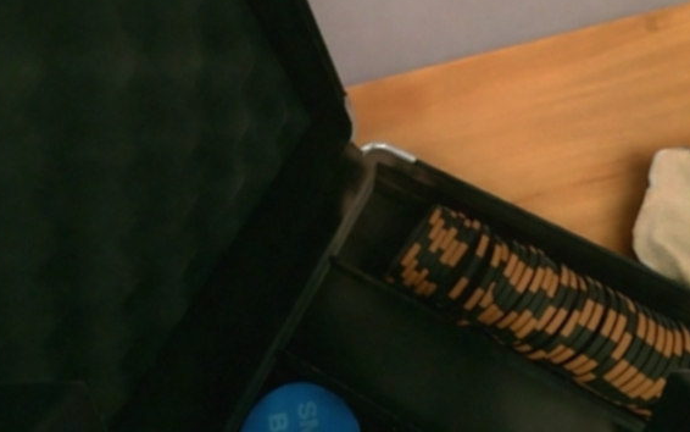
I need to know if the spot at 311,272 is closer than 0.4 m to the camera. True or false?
true
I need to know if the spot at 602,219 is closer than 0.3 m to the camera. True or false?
true
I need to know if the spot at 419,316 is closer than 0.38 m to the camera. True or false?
true
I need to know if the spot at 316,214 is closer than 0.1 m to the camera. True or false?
false
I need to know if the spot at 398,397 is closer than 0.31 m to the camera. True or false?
true
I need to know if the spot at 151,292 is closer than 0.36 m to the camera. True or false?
true
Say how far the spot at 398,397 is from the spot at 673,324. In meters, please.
Roughly 0.110 m in a straight line.
